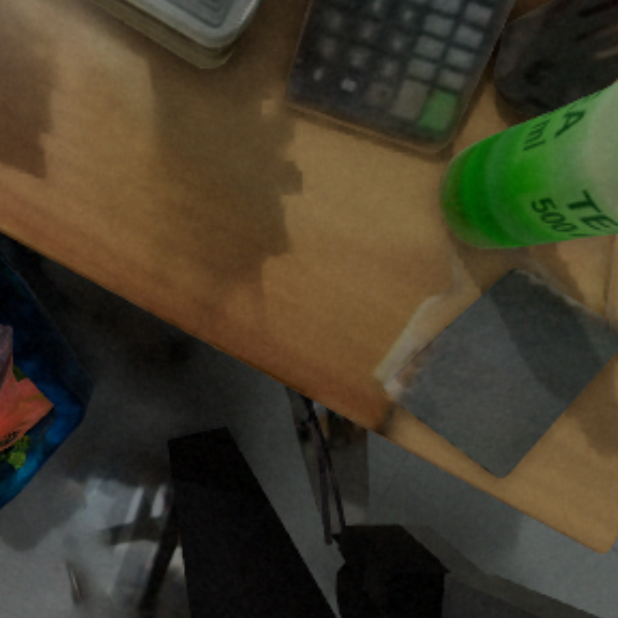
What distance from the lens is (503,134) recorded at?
0.343 meters

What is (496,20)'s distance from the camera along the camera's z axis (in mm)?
363

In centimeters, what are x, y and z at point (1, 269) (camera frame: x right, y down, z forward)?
(-59.9, -7.6, 77.5)

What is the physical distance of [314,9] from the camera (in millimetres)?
329

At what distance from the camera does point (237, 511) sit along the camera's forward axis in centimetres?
69.3

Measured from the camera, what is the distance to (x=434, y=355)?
0.388 meters

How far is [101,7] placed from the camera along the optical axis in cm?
29.6

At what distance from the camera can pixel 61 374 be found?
77.6 cm

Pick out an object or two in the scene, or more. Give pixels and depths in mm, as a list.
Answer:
- black calculator (419,63): 357 mm
- flat dark grey square (447,385): 392 mm

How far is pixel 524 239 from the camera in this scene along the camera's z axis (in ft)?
1.151
